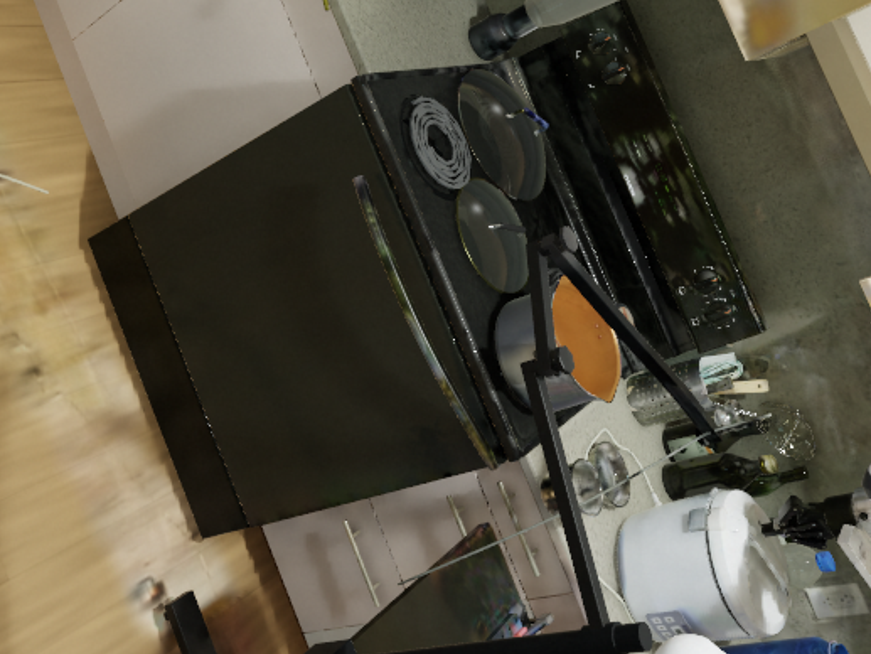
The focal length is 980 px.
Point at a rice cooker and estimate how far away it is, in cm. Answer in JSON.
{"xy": [730, 565], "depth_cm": 178.0}
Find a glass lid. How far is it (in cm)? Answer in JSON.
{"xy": [489, 231], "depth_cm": 191.1}
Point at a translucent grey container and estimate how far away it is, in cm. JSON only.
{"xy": [545, 10], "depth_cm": 215.5}
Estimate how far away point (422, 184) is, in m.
1.852
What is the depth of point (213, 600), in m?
2.294
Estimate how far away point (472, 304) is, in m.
1.834
